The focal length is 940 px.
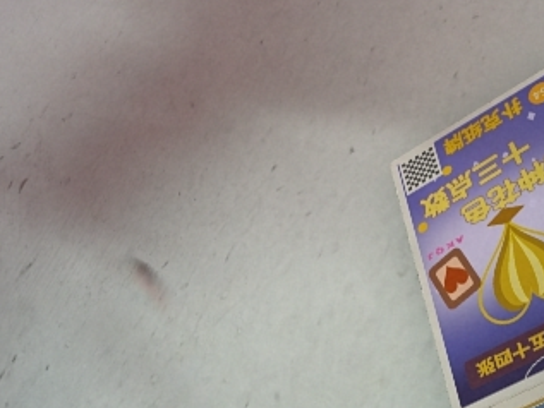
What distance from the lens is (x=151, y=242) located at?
0.374 metres

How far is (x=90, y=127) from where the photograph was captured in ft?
1.485

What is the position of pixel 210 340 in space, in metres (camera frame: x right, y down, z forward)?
(-0.021, 0.047, 0.324)

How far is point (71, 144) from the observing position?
0.457 m

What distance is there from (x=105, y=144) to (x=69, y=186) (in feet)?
0.085

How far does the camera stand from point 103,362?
14.09 inches

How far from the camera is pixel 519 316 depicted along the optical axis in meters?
0.226

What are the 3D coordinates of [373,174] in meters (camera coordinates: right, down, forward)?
(0.034, -0.010, 0.310)

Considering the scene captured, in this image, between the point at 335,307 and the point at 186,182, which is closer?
the point at 335,307

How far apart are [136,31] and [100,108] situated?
0.045 metres

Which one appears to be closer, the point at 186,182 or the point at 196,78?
the point at 186,182

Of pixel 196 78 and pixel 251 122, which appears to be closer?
pixel 251 122

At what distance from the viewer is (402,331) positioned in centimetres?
27.1

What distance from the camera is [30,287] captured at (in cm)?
41.9

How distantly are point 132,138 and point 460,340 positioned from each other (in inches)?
8.93

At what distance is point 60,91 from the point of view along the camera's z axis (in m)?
0.492
